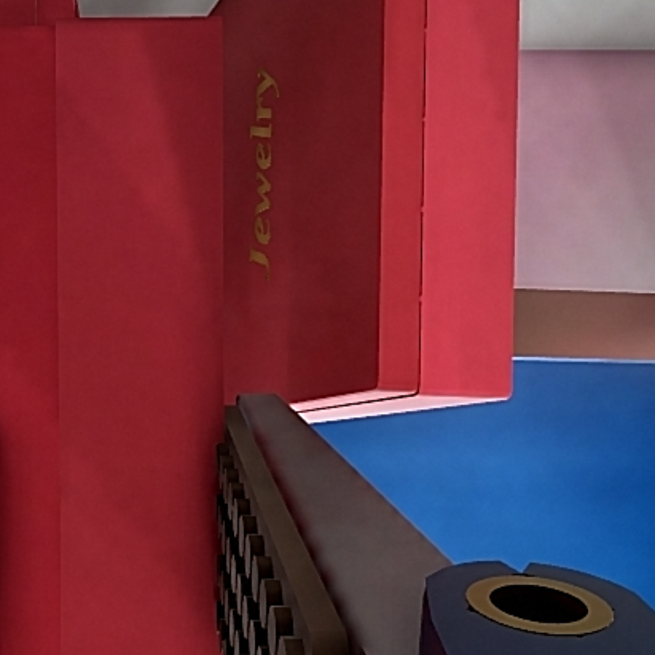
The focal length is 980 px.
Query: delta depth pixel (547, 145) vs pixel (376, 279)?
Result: 4.2 in
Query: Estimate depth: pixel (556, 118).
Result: 10.2 in
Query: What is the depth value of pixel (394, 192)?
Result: 6.0 in
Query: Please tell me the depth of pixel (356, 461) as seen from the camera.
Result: 33.8 in
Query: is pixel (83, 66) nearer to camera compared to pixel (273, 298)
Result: yes
